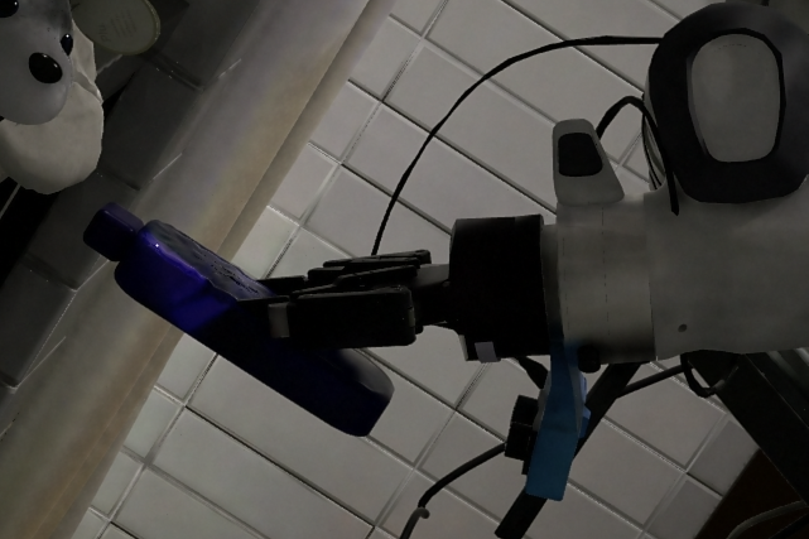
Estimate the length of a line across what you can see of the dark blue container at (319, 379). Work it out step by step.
Real size ≈ 15.8 cm
Opposite edges: (128, 246), (383, 411)
Size in pixels = √((383 − 128)² + (411 − 246)²) = 304 px
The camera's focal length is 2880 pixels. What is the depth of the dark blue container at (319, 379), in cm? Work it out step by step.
Depth = focal length × real size / size in pixels = 2880 × 15.8 / 304 = 149.7 cm
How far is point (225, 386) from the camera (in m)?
2.92
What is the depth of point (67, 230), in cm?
176.6
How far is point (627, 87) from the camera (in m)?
2.80
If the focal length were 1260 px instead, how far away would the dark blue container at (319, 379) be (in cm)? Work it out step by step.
Depth = focal length × real size / size in pixels = 1260 × 15.8 / 304 = 65.5 cm
